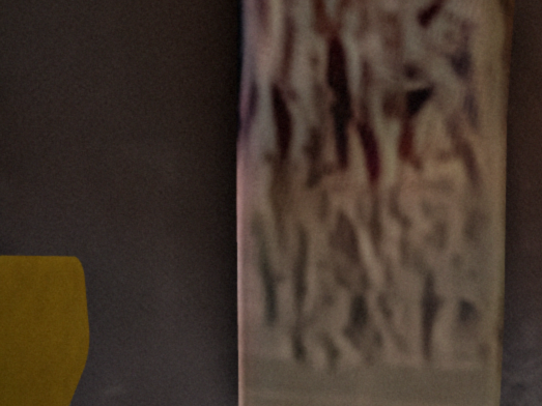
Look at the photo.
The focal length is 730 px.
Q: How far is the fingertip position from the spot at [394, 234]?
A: Approximately 0.059 meters.
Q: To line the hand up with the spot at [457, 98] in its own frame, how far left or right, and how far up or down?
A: Right 0.026 meters and up 0.017 meters.
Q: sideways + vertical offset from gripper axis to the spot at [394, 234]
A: Right 0.013 meters and down 0.011 meters.
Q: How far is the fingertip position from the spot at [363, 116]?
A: Approximately 0.064 meters.
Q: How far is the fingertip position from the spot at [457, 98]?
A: Approximately 0.070 meters.
